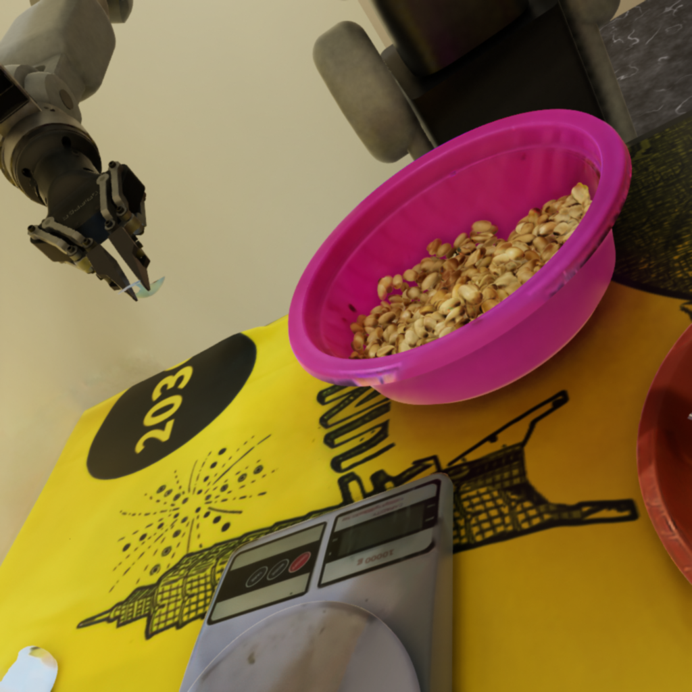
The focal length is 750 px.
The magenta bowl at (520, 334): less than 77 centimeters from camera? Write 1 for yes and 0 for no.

1

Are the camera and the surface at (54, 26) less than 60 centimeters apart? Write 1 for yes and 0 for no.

0

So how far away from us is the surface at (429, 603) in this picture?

Approximately 34.5 centimeters.

